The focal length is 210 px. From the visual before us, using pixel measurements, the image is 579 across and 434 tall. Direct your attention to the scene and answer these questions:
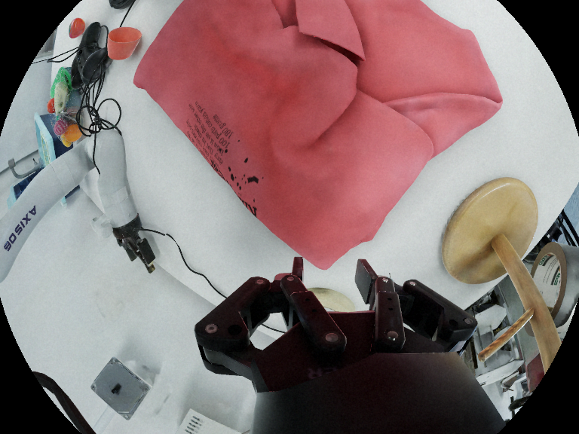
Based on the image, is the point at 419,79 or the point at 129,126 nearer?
the point at 419,79

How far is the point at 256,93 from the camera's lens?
175 mm

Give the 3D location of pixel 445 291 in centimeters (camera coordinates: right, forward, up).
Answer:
(24.3, 24.5, -11.7)

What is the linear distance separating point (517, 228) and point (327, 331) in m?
0.288

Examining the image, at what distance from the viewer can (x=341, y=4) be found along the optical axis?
0.102 meters

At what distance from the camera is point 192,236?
35.9 cm

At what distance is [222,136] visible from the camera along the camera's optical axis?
7.92 inches

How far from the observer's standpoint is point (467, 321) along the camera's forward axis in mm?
67

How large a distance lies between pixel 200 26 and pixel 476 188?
356mm

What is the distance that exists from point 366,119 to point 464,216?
0.155 m

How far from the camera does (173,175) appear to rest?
11.69 inches

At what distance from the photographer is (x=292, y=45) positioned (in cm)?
12.5

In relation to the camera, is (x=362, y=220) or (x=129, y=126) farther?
(x=129, y=126)

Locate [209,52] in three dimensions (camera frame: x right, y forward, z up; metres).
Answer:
(-0.086, 0.163, 0.179)

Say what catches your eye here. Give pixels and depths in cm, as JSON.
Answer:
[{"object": "red toy cup", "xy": [127, 50], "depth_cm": 17.3}, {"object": "red shirt", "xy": [268, 98], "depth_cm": 17.3}, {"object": "wooden mug tree", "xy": [494, 212], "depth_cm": 15.5}]

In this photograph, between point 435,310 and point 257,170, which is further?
point 257,170

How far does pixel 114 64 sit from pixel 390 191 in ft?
1.680

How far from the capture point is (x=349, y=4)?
110 millimetres
